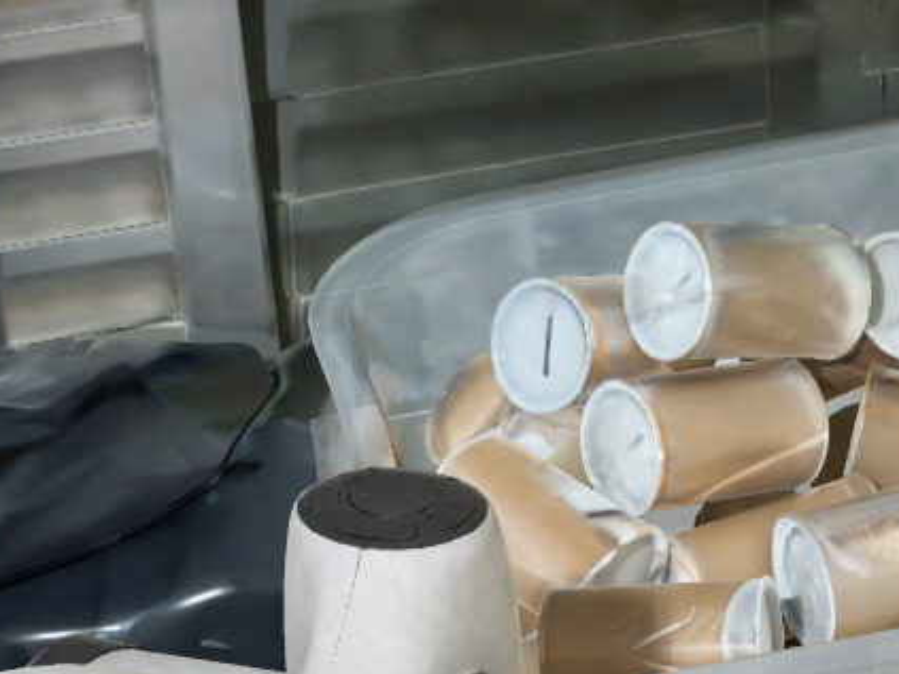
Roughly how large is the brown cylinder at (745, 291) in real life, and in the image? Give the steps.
Physical size ≈ 11.7 cm
Edges: (622, 291), (871, 291)
Size in the image = 871 - 622 = 249 px
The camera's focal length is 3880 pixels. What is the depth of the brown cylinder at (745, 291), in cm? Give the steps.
Depth = focal length * physical size / size in the image = 3880 * 11.7 / 249 = 182.3 cm
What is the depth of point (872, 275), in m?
1.857
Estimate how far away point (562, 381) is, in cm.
182.2
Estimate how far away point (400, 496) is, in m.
1.401
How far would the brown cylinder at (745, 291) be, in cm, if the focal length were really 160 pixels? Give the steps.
Depth = focal length * physical size / size in the image = 160 * 11.7 / 249 = 7.5 cm
